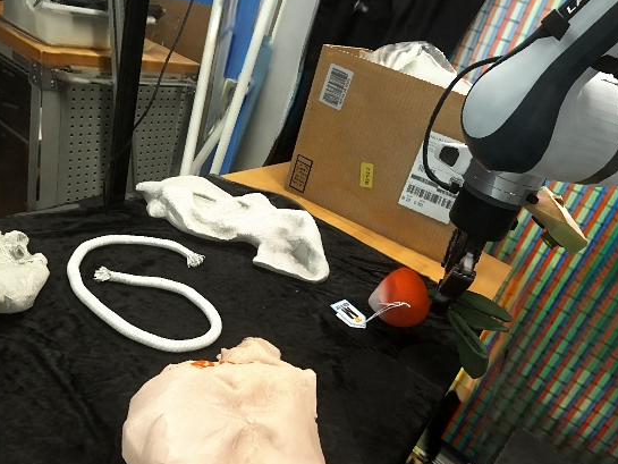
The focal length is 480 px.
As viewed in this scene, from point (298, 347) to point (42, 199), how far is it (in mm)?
1071

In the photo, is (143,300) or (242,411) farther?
(143,300)

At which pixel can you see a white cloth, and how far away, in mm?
(280, 251), 762 mm

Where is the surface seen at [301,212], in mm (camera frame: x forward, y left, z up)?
(782, 13, 32)

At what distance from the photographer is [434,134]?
875mm

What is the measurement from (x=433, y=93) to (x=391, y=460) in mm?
624

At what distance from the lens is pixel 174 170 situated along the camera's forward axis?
1.69 meters

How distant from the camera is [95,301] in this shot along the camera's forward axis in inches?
21.49

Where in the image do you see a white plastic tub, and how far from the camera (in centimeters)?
(95, 30), 129.1 centimeters

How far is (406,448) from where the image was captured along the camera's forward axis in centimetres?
50.4

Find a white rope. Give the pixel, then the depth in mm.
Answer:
(192, 296), 608 mm

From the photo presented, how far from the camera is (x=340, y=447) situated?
0.48 metres

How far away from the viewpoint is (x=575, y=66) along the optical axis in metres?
0.35

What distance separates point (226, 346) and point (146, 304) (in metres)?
0.11

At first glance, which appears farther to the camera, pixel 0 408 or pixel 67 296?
pixel 67 296

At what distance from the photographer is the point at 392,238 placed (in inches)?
38.44

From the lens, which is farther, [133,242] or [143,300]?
[133,242]

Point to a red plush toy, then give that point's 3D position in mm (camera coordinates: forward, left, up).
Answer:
(390, 303), at (605, -104, -91)

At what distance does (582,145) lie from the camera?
1.294ft

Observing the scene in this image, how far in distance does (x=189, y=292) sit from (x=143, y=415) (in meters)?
0.26

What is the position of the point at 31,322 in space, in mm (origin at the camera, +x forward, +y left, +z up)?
(509, 296, -97)
